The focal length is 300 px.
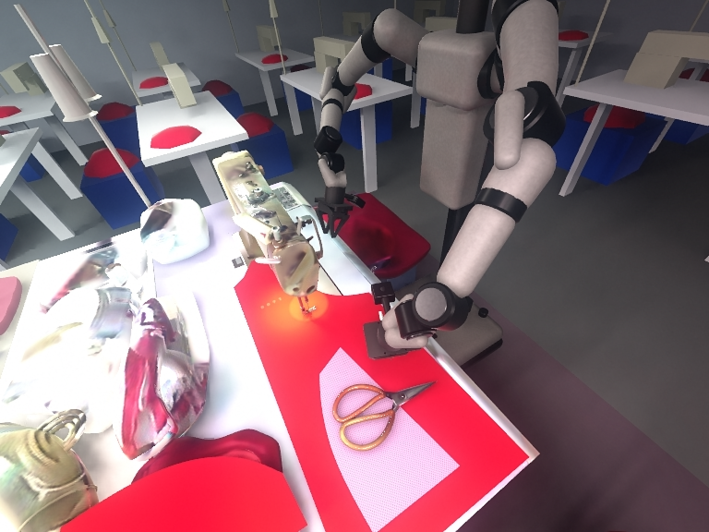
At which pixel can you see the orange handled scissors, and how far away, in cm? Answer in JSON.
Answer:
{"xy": [398, 395], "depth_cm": 59.0}

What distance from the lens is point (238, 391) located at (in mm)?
634

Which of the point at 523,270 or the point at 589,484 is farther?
the point at 523,270

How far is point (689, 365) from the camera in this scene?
4.432 ft

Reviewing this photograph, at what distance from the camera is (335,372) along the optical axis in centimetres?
64.2

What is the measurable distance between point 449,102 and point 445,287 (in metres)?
0.506

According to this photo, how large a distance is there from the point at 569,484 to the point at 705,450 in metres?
0.552

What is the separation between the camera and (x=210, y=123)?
1.901 metres

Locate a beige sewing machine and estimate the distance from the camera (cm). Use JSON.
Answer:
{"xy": [266, 213], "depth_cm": 66.9}

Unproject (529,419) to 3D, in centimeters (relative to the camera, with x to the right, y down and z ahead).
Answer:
(72.8, 63.9, 124.5)

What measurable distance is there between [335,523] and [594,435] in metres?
1.248

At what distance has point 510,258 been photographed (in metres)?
1.916

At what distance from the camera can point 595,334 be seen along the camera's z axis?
149.2cm

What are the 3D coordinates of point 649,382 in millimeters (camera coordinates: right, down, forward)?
(1292, 511, 1311)

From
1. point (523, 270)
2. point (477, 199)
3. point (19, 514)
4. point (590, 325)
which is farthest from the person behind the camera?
point (523, 270)

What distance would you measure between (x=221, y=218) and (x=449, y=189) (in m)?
0.809

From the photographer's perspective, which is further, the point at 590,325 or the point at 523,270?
the point at 523,270

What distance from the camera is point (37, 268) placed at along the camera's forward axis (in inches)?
38.67

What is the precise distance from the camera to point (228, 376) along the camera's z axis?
0.660m
